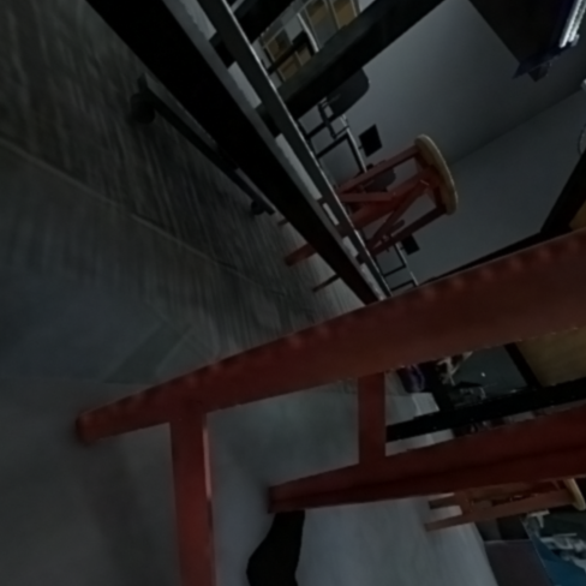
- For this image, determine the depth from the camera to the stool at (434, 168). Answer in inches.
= 46.0
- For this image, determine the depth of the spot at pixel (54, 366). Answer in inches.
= 12.2
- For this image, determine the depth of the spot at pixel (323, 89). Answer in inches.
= 32.7
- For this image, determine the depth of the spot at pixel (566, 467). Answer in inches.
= 13.3
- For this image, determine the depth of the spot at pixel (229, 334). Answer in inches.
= 26.1
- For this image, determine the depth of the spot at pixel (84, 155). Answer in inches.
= 20.6
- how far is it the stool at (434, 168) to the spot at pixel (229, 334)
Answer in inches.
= 39.4
